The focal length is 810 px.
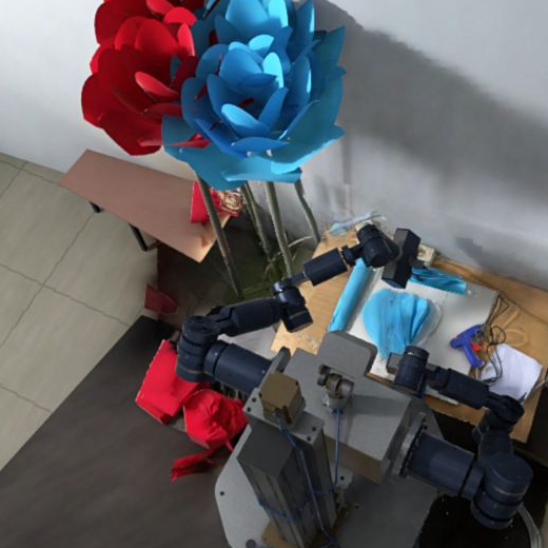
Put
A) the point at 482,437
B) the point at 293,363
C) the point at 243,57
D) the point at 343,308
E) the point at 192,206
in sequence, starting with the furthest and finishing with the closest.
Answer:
the point at 192,206, the point at 343,308, the point at 482,437, the point at 293,363, the point at 243,57

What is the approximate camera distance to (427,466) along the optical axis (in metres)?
1.82

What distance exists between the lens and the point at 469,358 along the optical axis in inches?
95.44

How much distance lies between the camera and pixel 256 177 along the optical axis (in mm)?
1770

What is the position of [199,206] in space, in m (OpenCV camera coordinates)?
(-0.253, -0.231, 2.767)

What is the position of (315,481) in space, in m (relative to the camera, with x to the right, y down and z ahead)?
(0.085, 0.423, 1.654)

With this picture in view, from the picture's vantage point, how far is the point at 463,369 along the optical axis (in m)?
2.43

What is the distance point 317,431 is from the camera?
141.1 cm

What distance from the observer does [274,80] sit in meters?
1.81

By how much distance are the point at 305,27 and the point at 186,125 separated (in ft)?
1.17

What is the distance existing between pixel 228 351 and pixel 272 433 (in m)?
0.58

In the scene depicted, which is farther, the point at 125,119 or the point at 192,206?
the point at 192,206

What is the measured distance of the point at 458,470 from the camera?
1801mm

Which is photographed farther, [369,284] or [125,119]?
[369,284]

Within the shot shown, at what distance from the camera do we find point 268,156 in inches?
73.41

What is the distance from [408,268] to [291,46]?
30.43 inches

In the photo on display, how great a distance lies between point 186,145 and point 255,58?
0.816 feet
